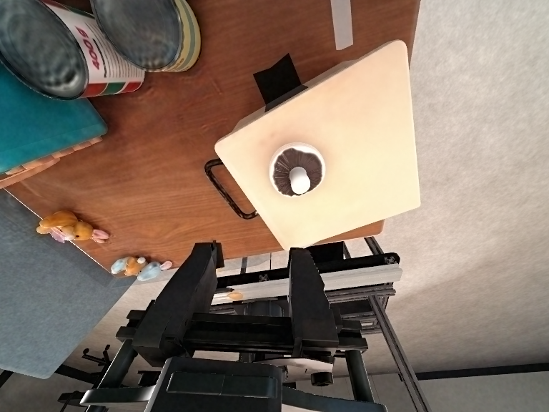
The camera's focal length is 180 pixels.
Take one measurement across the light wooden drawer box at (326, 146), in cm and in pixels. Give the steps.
Physical size: about 16.0 cm
Edges: (221, 160), (414, 136)
Size in pixels = sqrt((414 - 221)^2 + (160 - 136)^2) = 194 px
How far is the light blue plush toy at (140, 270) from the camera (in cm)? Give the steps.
Physical size: about 4.3 cm
Edges: (139, 280), (142, 257)
Size in pixels = sqrt((142 - 139)^2 + (280 - 257)^2) = 23 px
Depth = focal length * physical size / size in pixels = 180 * 4.3 / 23 = 33.7 cm
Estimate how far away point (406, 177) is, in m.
0.170
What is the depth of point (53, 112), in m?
0.167
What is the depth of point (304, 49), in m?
0.195
